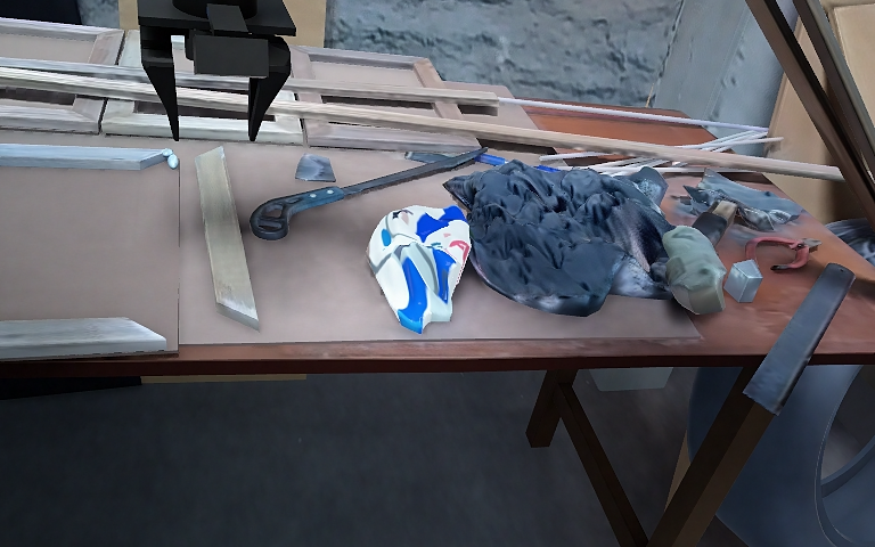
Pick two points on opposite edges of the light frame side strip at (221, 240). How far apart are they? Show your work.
Physical size ≈ 3.1 cm
Endpoints: (206, 244), (241, 237)
Size in the image = √((241 - 206)² + (244 - 237)²) = 36 px
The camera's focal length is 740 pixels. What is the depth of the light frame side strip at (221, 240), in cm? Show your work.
Depth = focal length · physical size / size in the image = 740 · 3.1 / 36 = 63.7 cm
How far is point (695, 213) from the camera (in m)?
0.892
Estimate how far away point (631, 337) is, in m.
0.644
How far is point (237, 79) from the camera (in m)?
0.902
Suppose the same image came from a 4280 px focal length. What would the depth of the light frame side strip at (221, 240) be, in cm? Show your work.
Depth = focal length · physical size / size in the image = 4280 · 3.1 / 36 = 368.6 cm
